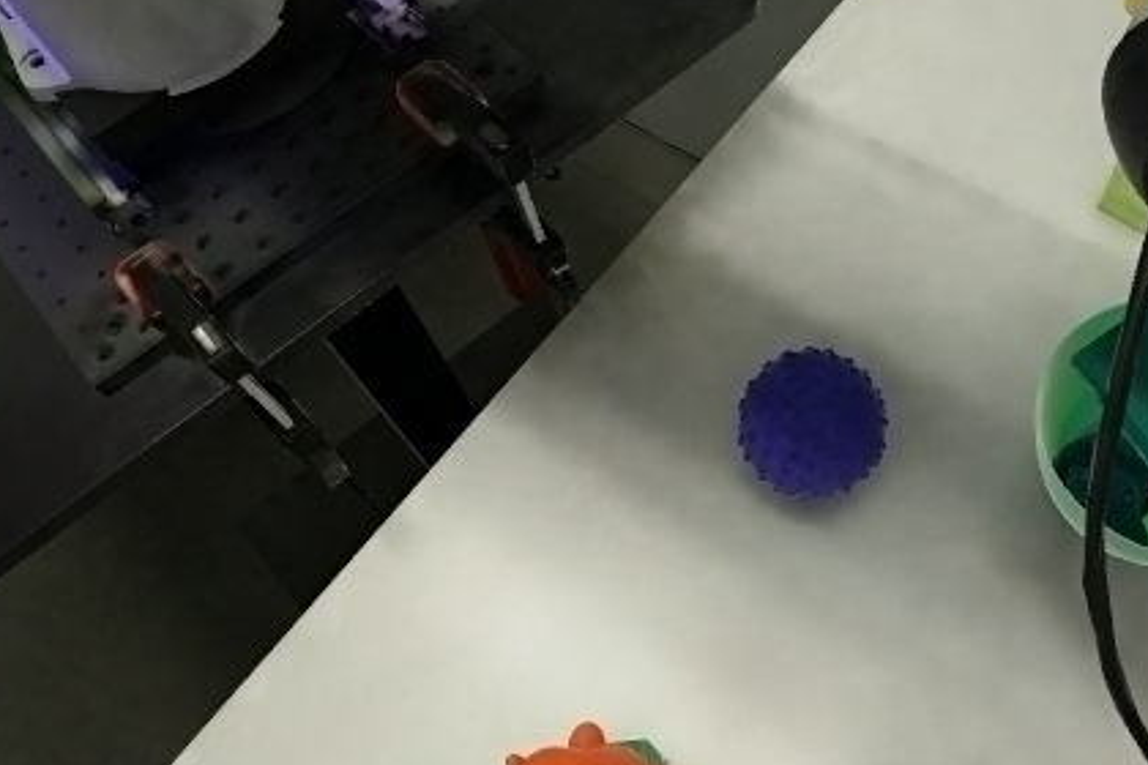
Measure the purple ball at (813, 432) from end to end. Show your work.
True size ~ 8.0 cm
Opposite edges: (813, 349), (813, 496)
Size in the image = 496 - 349 = 147 px
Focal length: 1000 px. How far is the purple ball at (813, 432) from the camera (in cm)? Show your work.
Distance = focal length * true size / size in the image = 1000 * 8.0 / 147 = 54.4 cm
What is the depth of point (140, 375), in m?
0.542
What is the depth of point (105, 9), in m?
0.510
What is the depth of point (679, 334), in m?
0.648
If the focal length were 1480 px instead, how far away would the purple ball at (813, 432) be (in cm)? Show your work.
Distance = focal length * true size / size in the image = 1480 * 8.0 / 147 = 80.5 cm
